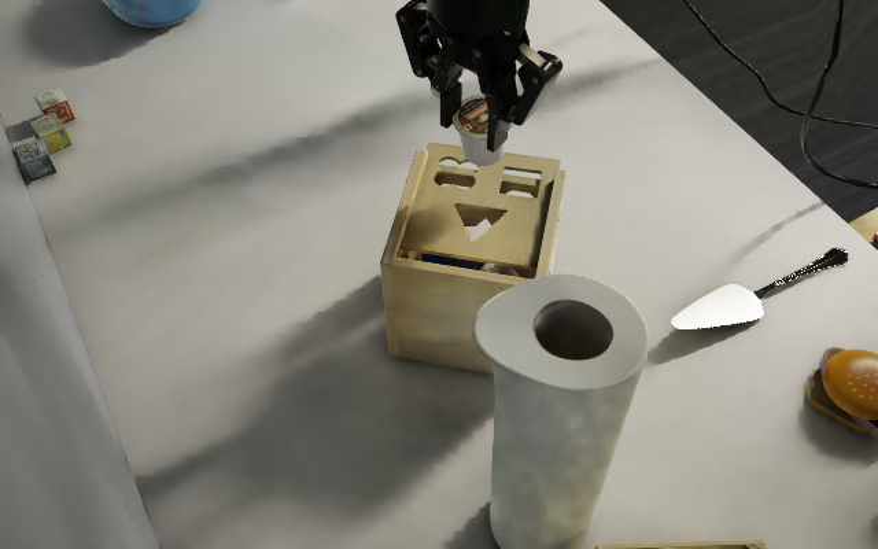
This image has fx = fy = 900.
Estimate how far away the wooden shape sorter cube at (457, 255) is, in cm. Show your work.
True size ≈ 14.3 cm
Opposite edges: (385, 244), (552, 270)
Apparent size = sqrt((552 - 385)^2 + (270 - 244)^2) = 169 px
Depth = focal length * true size / apparent size = 900 * 14.3 / 169 = 76.2 cm
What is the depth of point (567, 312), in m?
0.569
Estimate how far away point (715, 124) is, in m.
1.061
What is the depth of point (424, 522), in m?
0.762
